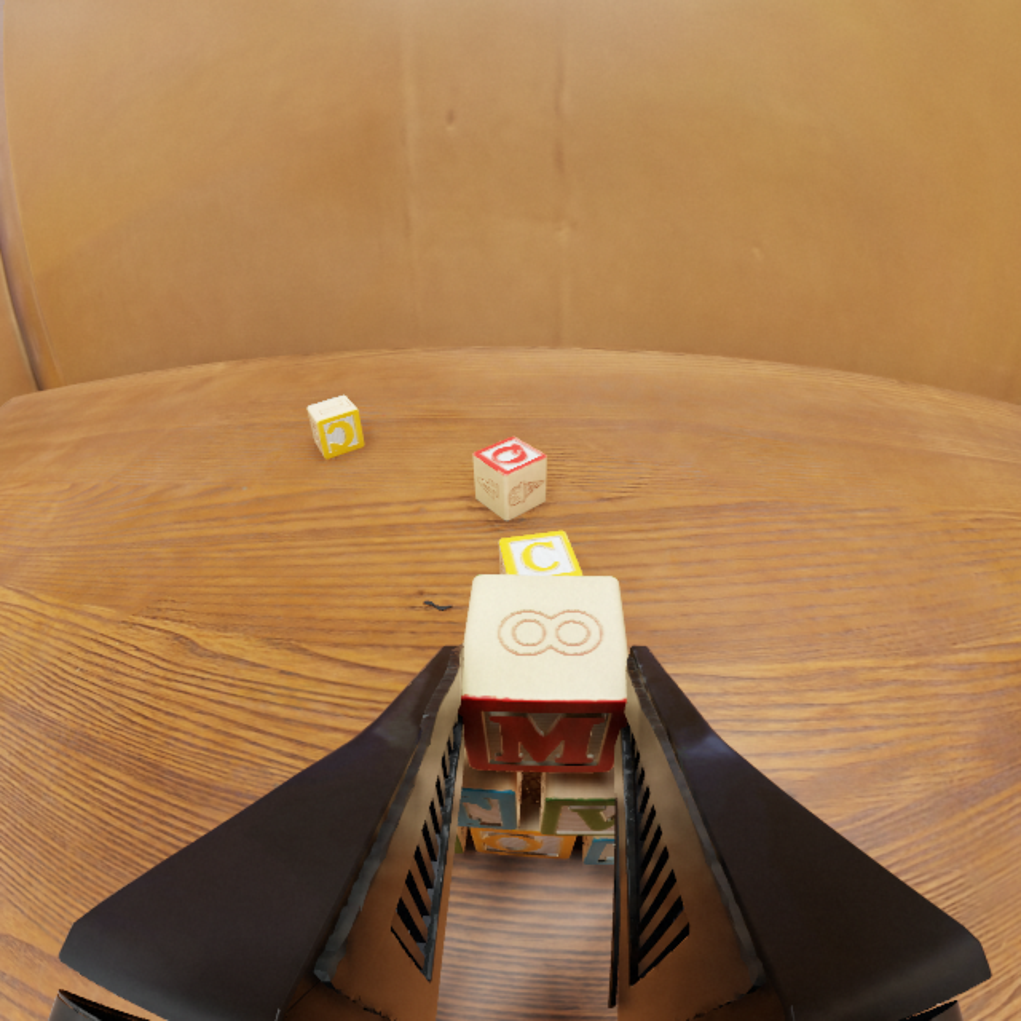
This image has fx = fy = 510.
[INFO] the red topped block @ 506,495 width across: 4.0 centimeters.
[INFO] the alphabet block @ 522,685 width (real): 2.8 centimeters.
